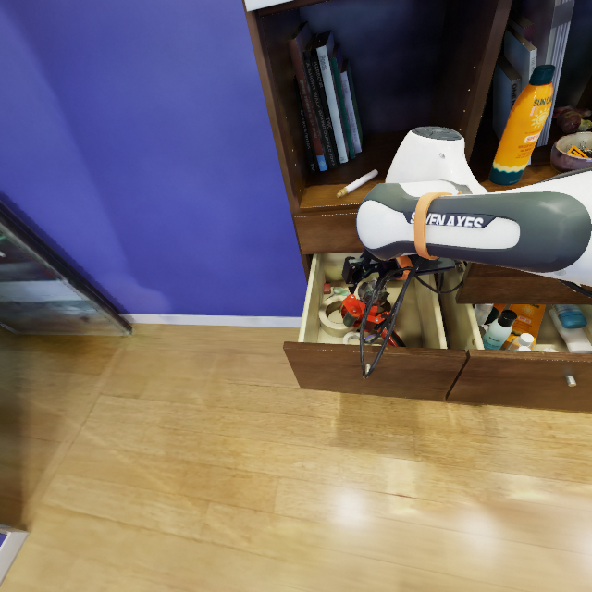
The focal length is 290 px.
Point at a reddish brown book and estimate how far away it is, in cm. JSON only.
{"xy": [297, 49], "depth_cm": 58.6}
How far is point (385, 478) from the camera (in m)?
1.220
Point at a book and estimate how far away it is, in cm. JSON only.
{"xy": [337, 51], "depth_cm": 65.8}
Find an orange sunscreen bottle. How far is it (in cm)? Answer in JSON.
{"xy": [525, 138], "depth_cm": 52.6}
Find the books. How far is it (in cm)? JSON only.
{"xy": [351, 100], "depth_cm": 71.3}
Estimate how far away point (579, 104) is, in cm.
73.2
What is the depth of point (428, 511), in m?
1.126
